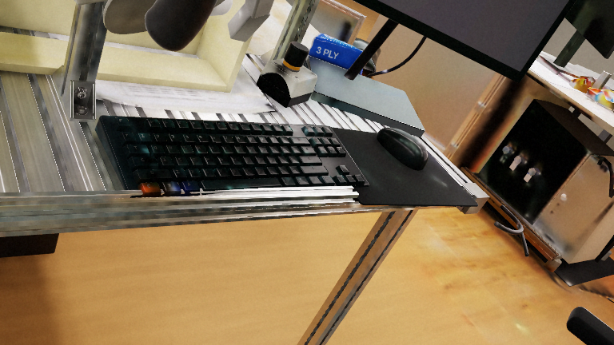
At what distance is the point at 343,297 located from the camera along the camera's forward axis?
1.083 meters

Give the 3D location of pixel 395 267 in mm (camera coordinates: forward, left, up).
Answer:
(1963, -330, -354)

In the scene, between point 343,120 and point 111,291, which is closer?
point 343,120

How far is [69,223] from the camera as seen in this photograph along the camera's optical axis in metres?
0.510

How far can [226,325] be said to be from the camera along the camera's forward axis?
1421 mm

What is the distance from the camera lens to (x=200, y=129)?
0.661 meters

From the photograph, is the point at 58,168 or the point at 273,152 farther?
the point at 273,152

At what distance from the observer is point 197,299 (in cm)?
145.0

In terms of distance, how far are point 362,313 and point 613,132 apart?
1.141 metres

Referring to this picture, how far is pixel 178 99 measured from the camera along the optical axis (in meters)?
0.752

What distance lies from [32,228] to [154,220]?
4.75 inches

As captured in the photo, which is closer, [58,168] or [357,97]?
[58,168]

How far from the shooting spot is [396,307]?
5.839ft

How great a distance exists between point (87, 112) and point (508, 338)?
5.728ft

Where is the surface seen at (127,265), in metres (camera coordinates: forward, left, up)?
(1.443, 0.492, -0.256)

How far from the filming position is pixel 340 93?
990 mm

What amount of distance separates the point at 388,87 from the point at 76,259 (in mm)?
923
